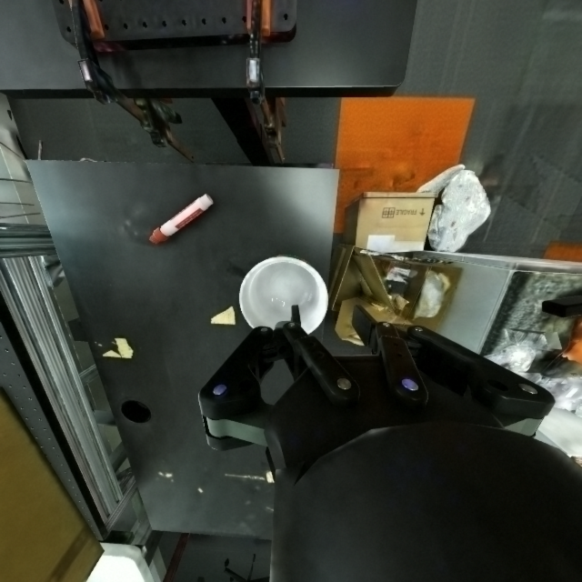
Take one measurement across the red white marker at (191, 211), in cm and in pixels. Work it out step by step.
True size ≈ 9.8 cm
Opposite edges: (162, 233), (210, 197)
Size in the image = √((210 - 162)² + (233 - 197)²) = 60 px
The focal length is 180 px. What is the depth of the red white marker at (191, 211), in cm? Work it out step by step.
Depth = focal length · true size / size in the image = 180 · 9.8 / 60 = 29.4 cm
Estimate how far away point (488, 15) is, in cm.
73.0
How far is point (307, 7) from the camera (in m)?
0.220
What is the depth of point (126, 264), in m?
0.323
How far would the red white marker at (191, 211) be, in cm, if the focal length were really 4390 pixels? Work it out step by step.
Depth = focal length · true size / size in the image = 4390 · 9.8 / 60 = 717.0 cm
